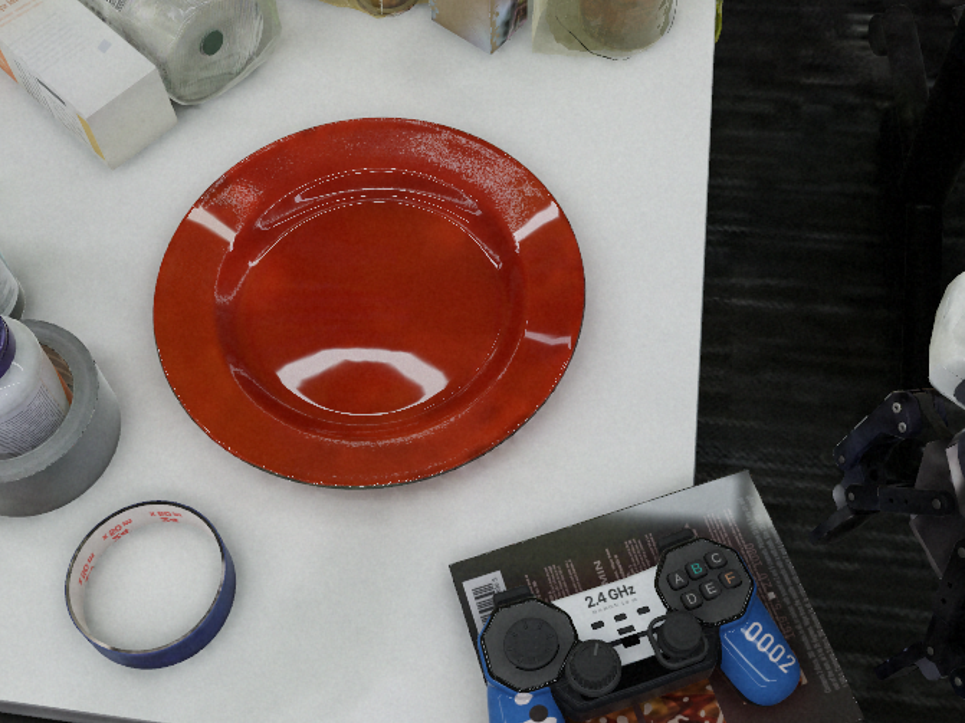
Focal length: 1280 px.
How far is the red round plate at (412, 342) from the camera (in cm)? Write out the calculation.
True size ≈ 25.8 cm
Opposite edges: (152, 304), (585, 304)
Size in pixels = 585 - 152 = 433 px
Distance = focal length × true size / size in pixels = 1280 × 25.8 / 433 = 76.3 cm
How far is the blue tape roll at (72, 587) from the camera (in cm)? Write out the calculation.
True size ≈ 8.6 cm
Opposite edges: (92, 645), (212, 524)
Size in pixels = √((212 - 92)² + (645 - 524)²) = 170 px
Distance = focal length × true size / size in pixels = 1280 × 8.6 / 170 = 64.8 cm
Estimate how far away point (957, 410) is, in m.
1.52
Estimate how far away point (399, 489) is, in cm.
72.0
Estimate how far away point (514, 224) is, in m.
0.79
